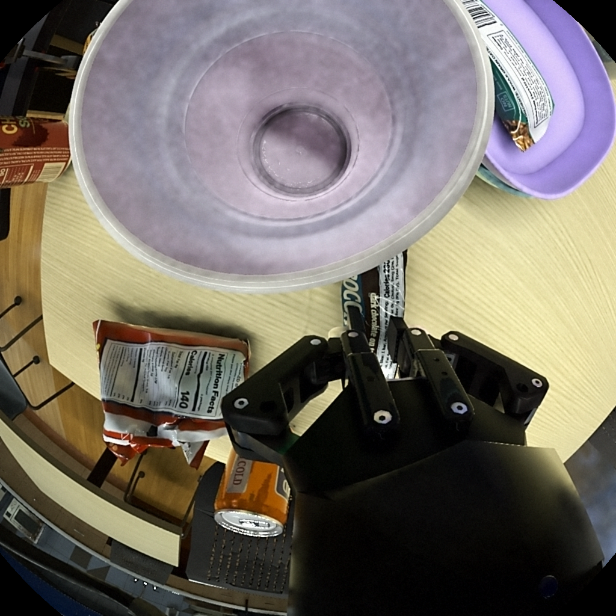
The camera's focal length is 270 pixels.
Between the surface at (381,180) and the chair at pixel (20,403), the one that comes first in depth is the surface at (381,180).
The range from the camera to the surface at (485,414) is 7 centimeters.
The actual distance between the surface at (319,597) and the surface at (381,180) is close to 10 centimeters.
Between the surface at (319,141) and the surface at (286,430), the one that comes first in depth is the surface at (286,430).
